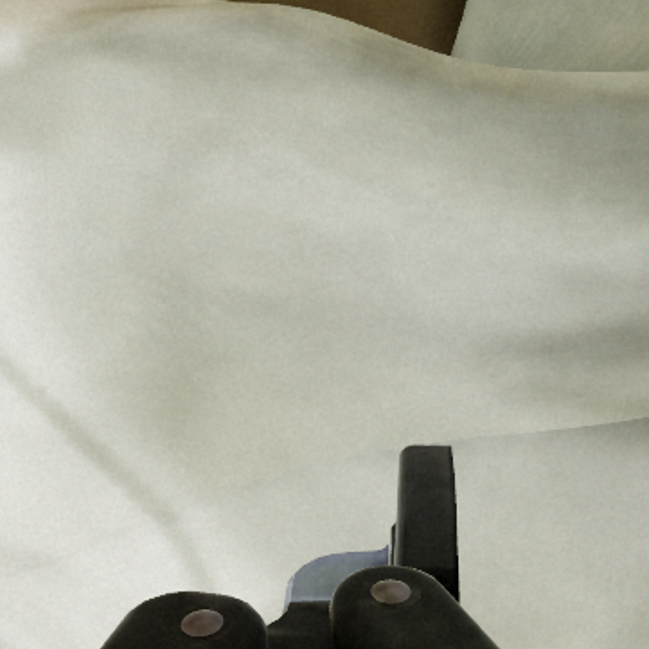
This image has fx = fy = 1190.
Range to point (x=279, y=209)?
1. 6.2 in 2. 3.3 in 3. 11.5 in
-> 1. 6.2 in
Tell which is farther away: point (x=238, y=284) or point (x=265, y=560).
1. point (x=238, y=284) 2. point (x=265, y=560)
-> 2. point (x=265, y=560)
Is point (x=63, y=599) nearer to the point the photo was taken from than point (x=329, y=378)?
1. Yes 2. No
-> 2. No
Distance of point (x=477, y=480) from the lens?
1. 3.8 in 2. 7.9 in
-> 2. 7.9 in
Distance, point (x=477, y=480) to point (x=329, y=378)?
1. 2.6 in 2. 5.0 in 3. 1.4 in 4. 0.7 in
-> 3. 1.4 in
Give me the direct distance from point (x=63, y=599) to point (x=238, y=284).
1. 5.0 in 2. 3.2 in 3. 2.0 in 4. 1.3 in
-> 1. 5.0 in
